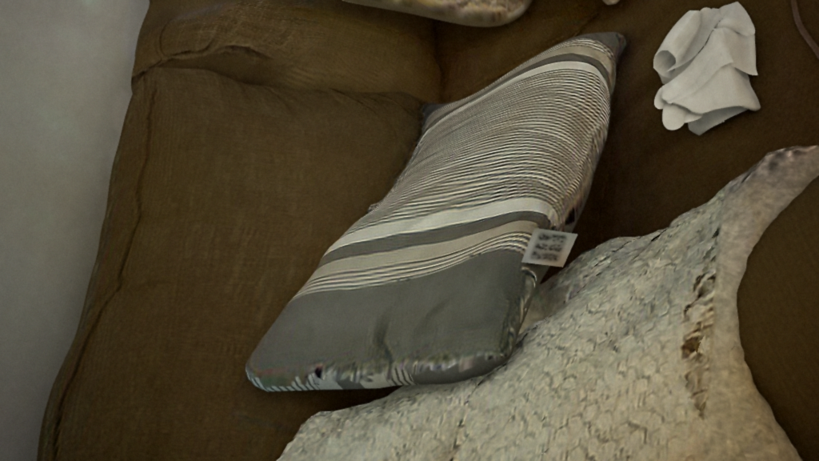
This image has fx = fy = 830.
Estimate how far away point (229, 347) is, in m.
0.912
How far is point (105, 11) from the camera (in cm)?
153.9
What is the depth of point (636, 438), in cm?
56.9
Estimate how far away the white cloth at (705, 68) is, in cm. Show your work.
Real span ≈ 11.8 cm
Edges: (657, 72), (755, 65)
Span in pixels = sqrt((755 - 657)^2 + (72 - 65)^2) = 98 px
Depth = focal length * real span / span in pixels = 830 * 11.8 / 98 = 99.9 cm
